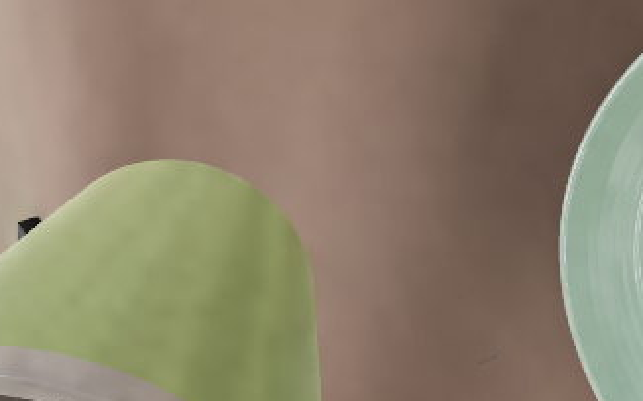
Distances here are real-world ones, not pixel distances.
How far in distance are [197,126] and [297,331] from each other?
398 millimetres

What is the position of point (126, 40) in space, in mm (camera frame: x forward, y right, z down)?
(565, -132, -109)

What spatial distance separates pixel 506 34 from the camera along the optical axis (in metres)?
0.33

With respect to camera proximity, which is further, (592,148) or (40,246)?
(592,148)

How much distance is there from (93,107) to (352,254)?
0.29m

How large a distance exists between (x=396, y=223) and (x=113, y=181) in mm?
258

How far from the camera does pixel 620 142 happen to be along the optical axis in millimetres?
284

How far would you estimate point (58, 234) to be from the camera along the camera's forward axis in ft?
0.43

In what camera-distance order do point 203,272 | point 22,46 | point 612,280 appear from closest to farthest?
point 203,272, point 612,280, point 22,46

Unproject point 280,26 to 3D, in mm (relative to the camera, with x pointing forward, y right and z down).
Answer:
(434, -21, -90)

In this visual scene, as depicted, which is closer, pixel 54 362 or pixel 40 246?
pixel 54 362

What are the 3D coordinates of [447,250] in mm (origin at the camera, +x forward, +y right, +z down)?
(384, 56, 22)

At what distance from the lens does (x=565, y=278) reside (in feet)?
0.99

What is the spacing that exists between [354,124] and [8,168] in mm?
522

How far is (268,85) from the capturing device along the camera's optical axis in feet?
1.49

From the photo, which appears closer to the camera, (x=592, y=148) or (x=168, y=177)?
(x=168, y=177)

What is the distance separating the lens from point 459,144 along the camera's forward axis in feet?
1.19

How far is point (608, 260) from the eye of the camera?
304mm

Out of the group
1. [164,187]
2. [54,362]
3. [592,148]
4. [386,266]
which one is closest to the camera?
[54,362]

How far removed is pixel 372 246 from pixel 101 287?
0.32 metres

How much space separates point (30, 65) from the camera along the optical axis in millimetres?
710

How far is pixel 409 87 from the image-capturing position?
0.38 m

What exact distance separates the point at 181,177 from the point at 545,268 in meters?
0.22
